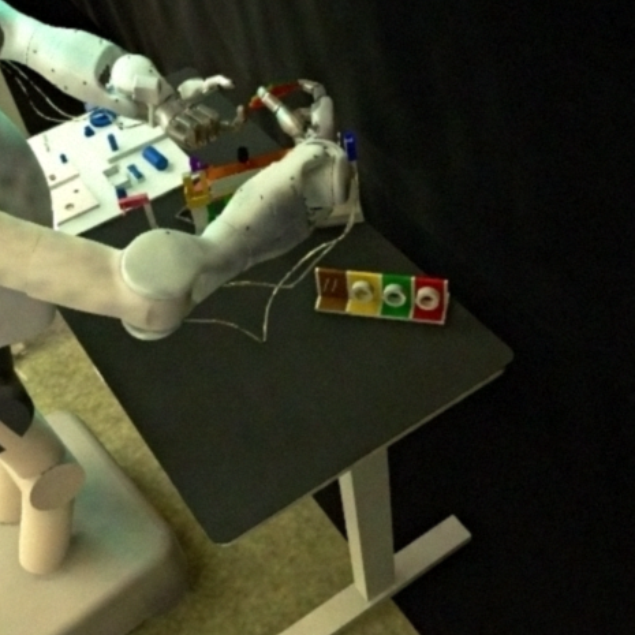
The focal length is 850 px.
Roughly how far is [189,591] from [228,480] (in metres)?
0.80

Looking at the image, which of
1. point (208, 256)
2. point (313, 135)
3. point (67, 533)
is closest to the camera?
point (208, 256)

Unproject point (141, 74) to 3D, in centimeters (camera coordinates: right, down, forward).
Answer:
(-31.3, -43.1, 153.9)

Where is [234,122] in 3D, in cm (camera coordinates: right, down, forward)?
(-14.8, -34.7, 153.7)

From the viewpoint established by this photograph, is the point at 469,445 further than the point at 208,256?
Yes

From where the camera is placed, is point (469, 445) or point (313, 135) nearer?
point (313, 135)

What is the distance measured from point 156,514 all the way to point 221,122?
88.0cm

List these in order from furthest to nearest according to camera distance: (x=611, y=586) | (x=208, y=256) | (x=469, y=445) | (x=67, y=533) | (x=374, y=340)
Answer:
(x=469, y=445)
(x=611, y=586)
(x=67, y=533)
(x=374, y=340)
(x=208, y=256)

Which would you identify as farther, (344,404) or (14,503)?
(14,503)

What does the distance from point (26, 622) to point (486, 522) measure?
107.2cm

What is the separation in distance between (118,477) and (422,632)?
2.565 ft

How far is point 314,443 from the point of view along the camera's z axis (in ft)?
4.49

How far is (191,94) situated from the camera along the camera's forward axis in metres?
1.54

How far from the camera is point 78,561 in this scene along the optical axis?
1.82 metres

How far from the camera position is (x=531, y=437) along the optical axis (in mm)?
2197

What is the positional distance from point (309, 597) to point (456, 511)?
0.42 m

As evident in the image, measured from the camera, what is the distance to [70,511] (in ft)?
5.73

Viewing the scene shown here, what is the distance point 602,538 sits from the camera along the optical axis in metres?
1.99

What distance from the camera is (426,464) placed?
7.131ft

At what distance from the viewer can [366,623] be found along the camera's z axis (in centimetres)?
191.3

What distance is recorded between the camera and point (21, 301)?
1340 millimetres

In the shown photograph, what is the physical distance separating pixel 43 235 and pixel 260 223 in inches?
11.33

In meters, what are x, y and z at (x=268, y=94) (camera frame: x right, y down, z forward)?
(-0.079, -0.356, 1.382)
